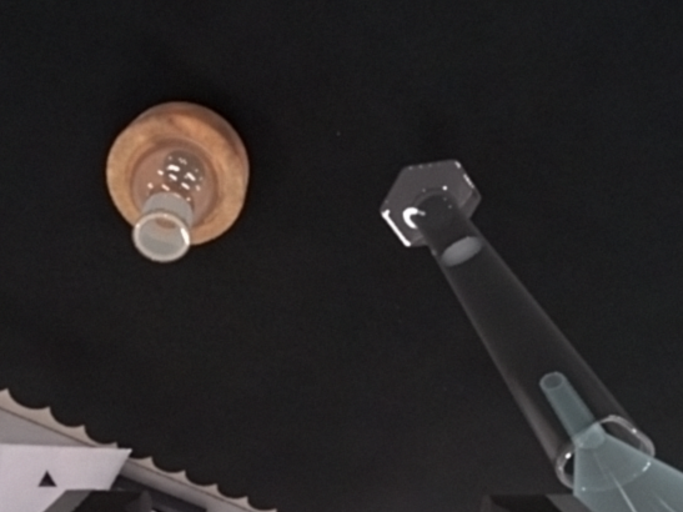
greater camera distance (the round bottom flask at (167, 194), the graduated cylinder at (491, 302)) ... the round bottom flask
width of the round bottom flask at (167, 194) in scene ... 4.3 centimeters
